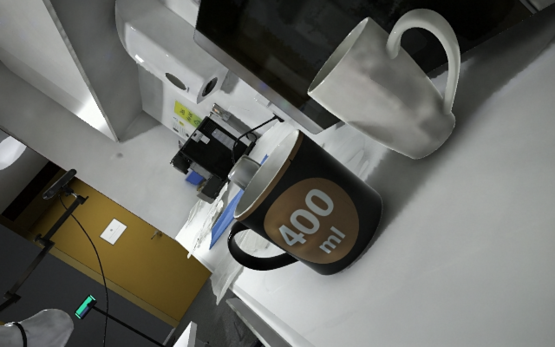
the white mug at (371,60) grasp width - 102 millimeters
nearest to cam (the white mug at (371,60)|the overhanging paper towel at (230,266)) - the white mug
